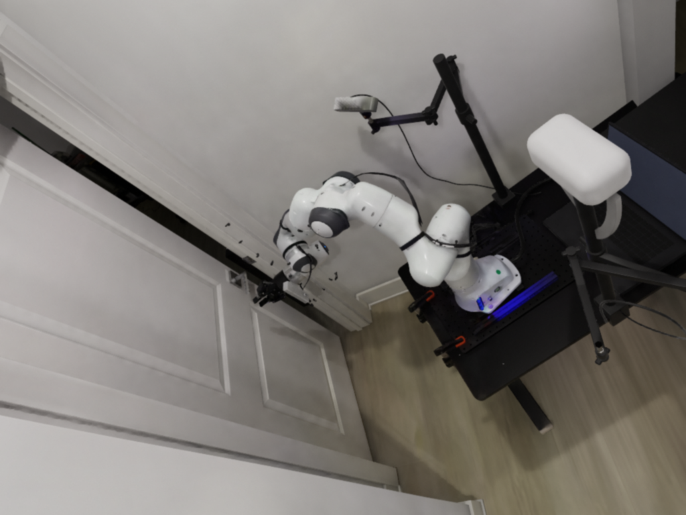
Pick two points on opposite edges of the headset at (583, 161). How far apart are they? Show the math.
Physical span ≈ 20.8 cm
Endpoints: (549, 120), (621, 207)
Apparent span = sqrt((621 - 549)^2 + (207 - 120)^2) = 113 px
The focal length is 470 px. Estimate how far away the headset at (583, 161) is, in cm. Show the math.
Distance = focal length * physical span / apparent span = 470 * 20.8 / 113 = 86.5 cm
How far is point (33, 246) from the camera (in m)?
1.24
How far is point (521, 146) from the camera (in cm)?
186.2
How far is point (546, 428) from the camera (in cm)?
189.3
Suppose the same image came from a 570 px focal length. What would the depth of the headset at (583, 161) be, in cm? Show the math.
Distance = focal length * physical span / apparent span = 570 * 20.8 / 113 = 104.9 cm
